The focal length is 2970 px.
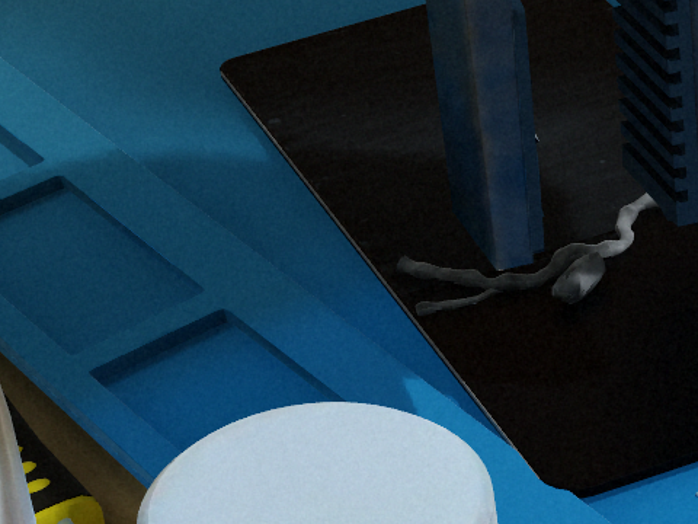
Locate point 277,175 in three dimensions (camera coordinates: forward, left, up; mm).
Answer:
(556, 13, 16)

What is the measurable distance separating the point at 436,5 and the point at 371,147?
0.105 m

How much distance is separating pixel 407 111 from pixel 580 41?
40 millimetres

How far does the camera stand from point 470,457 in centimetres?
28.3

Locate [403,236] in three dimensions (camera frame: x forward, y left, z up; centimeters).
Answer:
(52.6, -1.0, 0.5)

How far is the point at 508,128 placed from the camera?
17.54 inches

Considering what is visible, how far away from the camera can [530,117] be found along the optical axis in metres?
0.447

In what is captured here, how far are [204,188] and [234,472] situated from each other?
272mm

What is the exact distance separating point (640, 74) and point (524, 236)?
3.3 cm

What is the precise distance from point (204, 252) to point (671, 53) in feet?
0.371

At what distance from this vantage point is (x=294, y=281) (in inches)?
20.40

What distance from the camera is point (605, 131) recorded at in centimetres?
54.9

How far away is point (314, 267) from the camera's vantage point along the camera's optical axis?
52.7 cm

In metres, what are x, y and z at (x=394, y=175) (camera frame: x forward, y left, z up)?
(0.545, -0.008, 0.016)

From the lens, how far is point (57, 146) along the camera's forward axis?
0.569 meters

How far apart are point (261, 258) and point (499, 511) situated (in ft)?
0.293

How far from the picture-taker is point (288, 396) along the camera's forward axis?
494mm

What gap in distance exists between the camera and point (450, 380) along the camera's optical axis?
0.492 m
